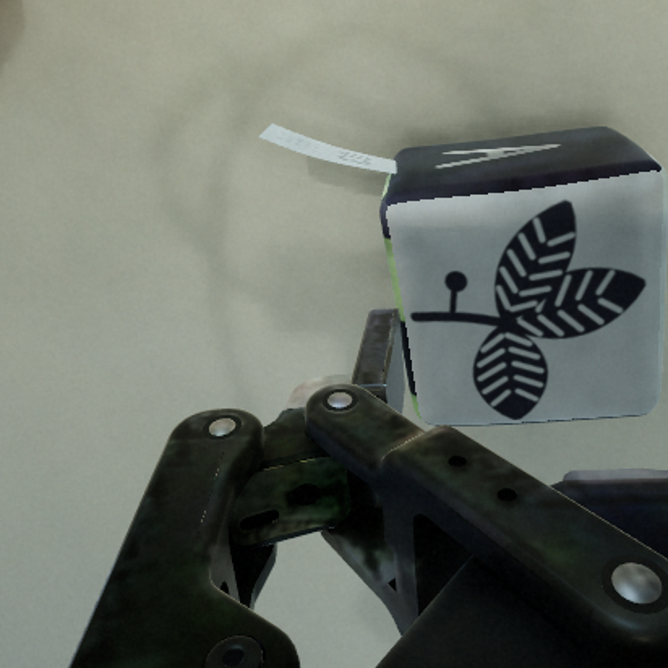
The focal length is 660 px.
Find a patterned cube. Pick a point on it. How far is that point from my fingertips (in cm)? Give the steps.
Where the fingertips would meet: at (576, 319), depth ≈ 16.9 cm
Patterned cube: at (483, 289), depth ≈ 18.7 cm
Forward = object depth − fingertip depth = 18.7 − 16.9 = 1.8 cm
Right of the fingertips ≈ -2.2 cm
Down from the fingertips ≈ -0.6 cm
Straight-line distance = √(forward² + right² + down²) = √(1.8² + (-2.2)² + (-0.6)²) = 2.9 cm
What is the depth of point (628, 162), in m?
0.181
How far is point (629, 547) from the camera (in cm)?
7.2
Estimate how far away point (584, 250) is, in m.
0.182
